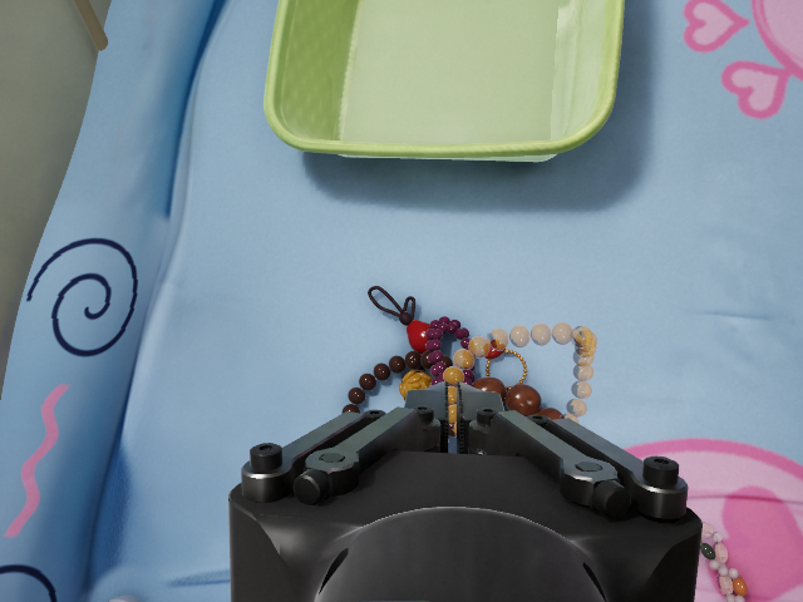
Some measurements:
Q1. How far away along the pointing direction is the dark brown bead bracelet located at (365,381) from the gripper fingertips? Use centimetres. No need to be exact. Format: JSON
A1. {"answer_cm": 10}

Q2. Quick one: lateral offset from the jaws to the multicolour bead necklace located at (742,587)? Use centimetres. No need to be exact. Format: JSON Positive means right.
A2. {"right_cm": 13}

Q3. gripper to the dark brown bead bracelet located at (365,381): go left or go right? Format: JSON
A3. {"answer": "left"}

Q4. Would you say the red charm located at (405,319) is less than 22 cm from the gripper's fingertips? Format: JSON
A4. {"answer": true}

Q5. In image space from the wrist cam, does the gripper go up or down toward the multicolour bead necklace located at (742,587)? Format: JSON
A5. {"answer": "down"}

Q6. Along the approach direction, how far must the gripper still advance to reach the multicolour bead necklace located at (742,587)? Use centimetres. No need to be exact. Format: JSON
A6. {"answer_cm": 4}

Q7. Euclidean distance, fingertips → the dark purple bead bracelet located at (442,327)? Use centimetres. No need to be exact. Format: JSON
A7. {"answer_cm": 10}

